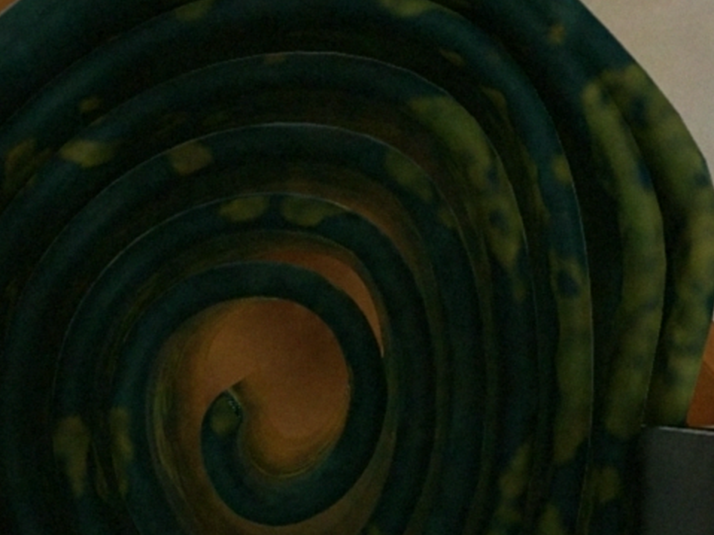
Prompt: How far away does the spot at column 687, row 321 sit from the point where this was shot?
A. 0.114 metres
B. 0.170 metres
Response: A.

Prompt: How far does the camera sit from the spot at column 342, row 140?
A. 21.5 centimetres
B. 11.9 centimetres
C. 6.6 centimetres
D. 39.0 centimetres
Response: B.

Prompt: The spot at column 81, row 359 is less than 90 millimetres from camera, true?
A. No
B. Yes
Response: A.

